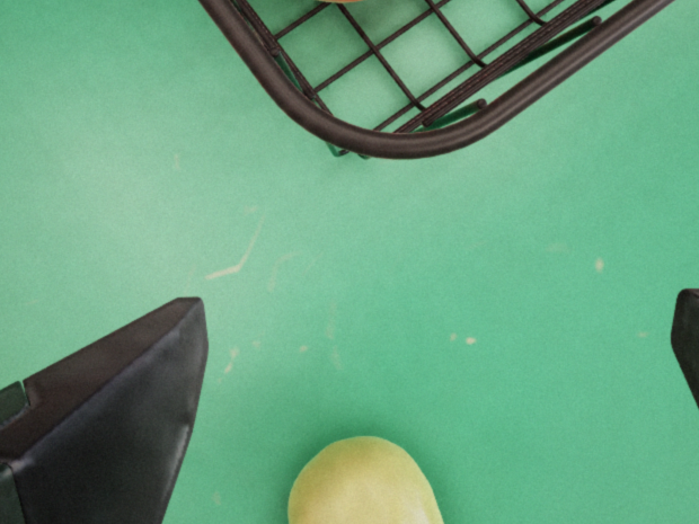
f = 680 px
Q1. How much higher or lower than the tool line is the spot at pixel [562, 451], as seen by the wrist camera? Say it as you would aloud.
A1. Down: ten centimetres

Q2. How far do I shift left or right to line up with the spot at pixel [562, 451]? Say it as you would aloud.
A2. Right: six centimetres

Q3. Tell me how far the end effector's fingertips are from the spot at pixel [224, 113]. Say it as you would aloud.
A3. Sixteen centimetres

